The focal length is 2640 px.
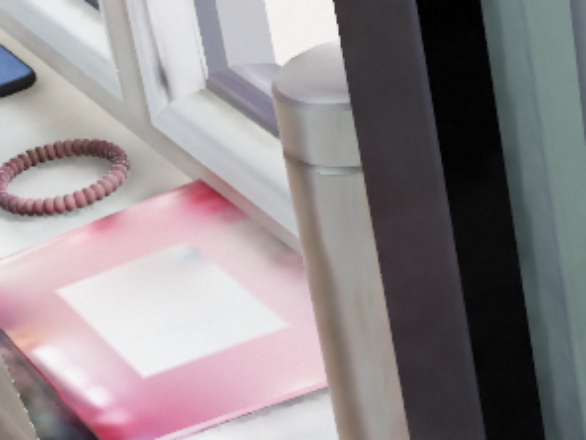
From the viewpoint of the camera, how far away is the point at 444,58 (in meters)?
0.832

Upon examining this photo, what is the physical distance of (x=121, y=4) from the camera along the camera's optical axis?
150.6 cm

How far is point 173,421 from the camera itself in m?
1.260

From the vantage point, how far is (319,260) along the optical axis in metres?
1.061

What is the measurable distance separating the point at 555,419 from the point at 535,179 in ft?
0.314

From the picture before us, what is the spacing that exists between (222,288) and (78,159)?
0.720 ft

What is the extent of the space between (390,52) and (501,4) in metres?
0.048

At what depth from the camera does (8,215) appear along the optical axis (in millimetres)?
1503

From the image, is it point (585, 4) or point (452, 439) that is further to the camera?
point (452, 439)

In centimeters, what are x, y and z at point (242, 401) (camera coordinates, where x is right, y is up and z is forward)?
(-2.4, -8.7, 126.4)

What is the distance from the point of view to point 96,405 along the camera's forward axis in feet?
4.220

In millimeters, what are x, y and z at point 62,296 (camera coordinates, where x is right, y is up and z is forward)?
(-122, -40, 1391)

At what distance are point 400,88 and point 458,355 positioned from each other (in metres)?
0.097

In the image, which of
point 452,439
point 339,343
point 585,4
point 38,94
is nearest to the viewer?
point 585,4

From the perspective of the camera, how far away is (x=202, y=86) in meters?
1.516

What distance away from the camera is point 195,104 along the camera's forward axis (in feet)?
4.929

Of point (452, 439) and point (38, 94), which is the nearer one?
point (452, 439)
